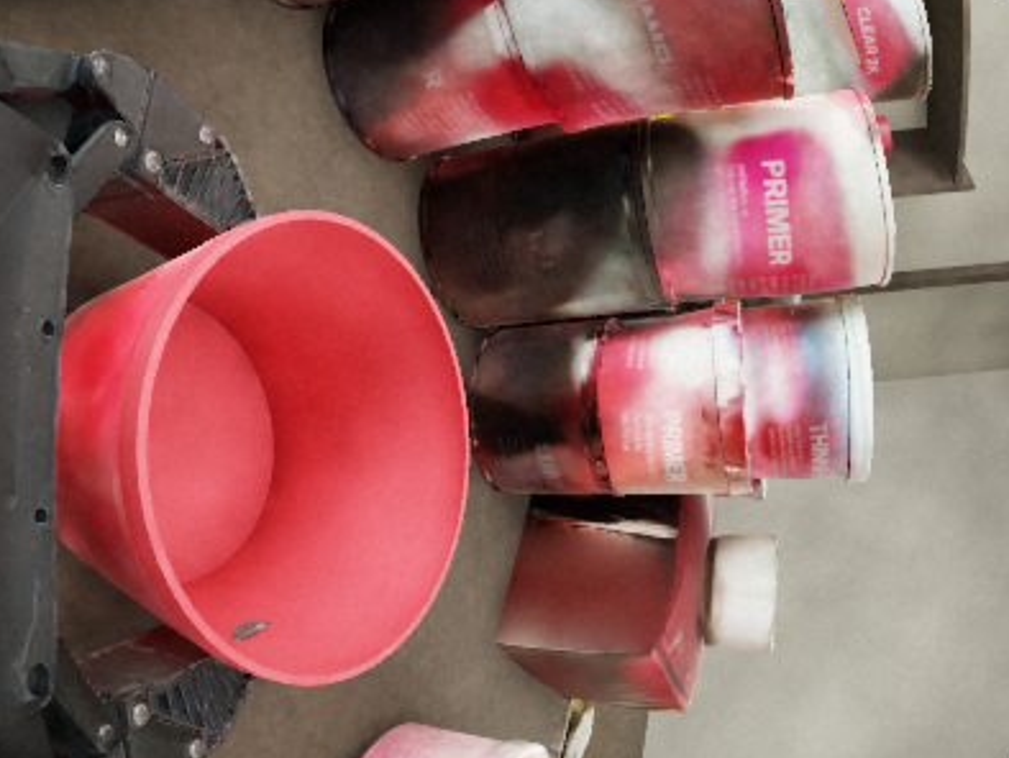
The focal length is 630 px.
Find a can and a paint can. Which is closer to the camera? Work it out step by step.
Can: pixel (636, 21), depth ≈ 21.9 cm
Paint can: pixel (580, 190), depth ≈ 29.6 cm
Comparison: 21.9 < 29.6
Closer: can
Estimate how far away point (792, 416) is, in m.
0.281
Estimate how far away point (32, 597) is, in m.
0.061
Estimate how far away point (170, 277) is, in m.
0.111
